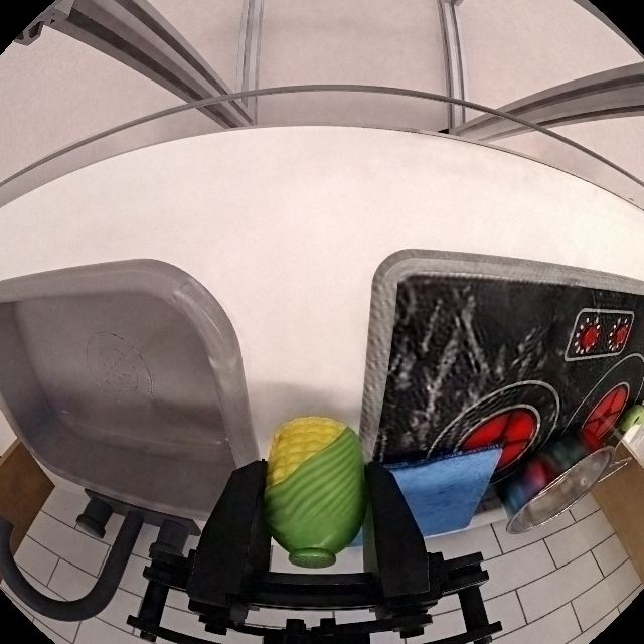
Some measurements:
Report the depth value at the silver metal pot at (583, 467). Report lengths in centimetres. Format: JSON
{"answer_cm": 14.4}
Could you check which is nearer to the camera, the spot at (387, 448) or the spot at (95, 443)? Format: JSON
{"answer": "spot at (387, 448)"}
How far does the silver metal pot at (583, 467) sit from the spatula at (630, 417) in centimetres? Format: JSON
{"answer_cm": 5.8}
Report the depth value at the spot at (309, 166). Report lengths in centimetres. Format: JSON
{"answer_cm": 8.3}
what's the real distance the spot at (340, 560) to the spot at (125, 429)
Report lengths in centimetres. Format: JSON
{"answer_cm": 21.4}
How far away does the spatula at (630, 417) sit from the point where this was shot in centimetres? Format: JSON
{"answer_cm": 12.5}
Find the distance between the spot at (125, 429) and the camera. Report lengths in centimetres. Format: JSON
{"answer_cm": 20.2}
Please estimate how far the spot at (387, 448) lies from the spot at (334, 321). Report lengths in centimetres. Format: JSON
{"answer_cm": 7.0}
